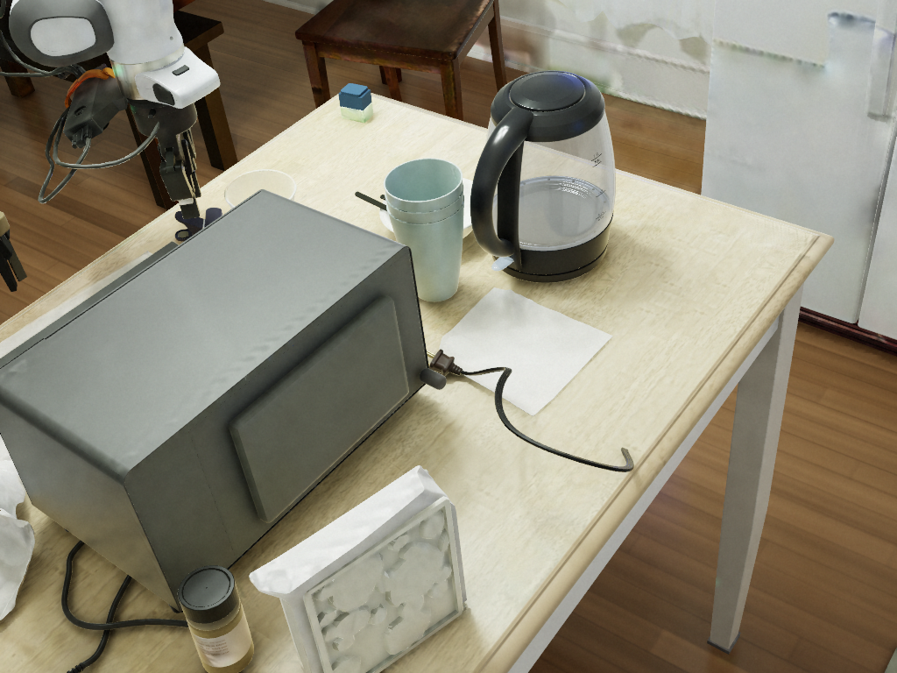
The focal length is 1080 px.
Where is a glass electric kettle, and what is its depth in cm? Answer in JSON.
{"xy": [554, 213], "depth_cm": 122.7}
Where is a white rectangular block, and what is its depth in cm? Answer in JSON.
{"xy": [384, 621], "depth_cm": 90.5}
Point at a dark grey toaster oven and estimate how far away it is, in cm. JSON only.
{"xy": [153, 397], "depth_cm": 91.2}
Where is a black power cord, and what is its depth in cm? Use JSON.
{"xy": [146, 622], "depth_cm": 98.6}
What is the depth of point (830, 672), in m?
1.857
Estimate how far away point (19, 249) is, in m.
3.050
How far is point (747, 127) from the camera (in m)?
2.217
